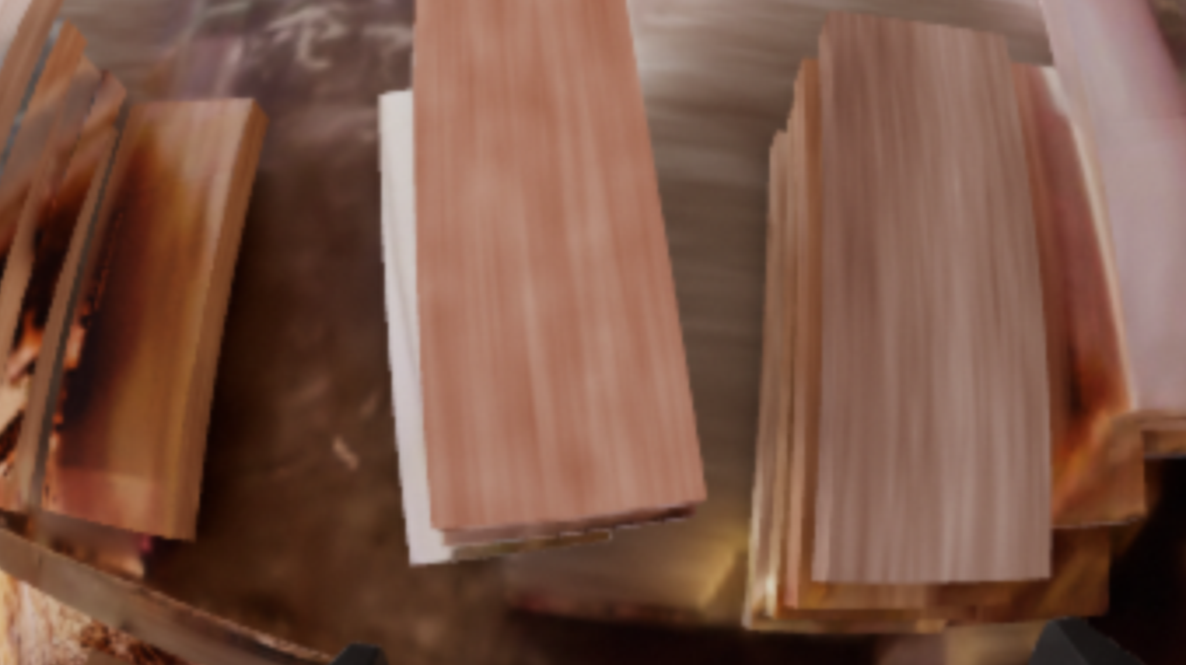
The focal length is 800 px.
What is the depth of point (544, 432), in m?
0.20
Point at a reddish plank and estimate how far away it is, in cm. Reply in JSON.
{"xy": [505, 61], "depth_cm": 25.1}
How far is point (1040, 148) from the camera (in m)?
0.30
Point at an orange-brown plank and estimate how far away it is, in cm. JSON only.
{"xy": [131, 295], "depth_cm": 30.1}
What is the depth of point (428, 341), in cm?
21.4
